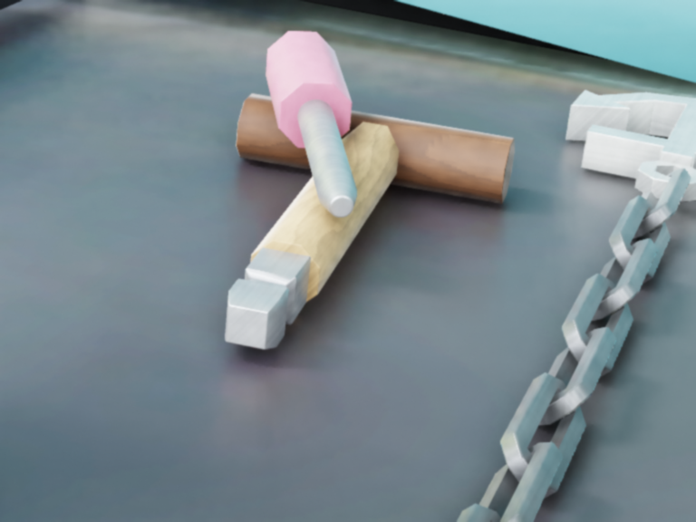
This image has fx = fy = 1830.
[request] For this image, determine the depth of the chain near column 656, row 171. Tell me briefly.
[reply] Maybe 44.0 cm.
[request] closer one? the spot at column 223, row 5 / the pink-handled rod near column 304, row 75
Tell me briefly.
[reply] The pink-handled rod near column 304, row 75 is nearer.
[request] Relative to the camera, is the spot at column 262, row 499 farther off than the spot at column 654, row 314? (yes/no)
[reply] No.
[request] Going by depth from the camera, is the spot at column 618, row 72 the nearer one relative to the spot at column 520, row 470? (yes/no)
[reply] No.
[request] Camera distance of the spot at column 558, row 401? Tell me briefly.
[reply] Depth: 31.9 cm.
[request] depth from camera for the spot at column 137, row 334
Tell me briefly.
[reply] 34.4 cm.
